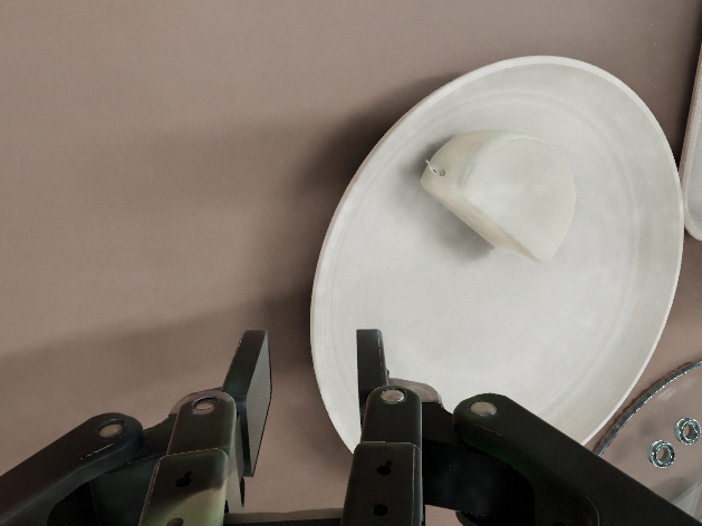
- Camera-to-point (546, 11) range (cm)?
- 24.9 centimetres.
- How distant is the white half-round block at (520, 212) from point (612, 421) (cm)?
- 19.6 centimetres.
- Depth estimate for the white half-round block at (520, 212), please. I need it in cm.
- 21.8 centimetres.
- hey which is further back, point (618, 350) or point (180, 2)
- Point (618, 350).
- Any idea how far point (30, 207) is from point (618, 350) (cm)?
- 28.0 centimetres.
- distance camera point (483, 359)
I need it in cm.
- 27.9 centimetres.
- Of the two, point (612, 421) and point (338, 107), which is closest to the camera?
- Point (338, 107).
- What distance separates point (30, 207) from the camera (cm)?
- 18.4 centimetres.
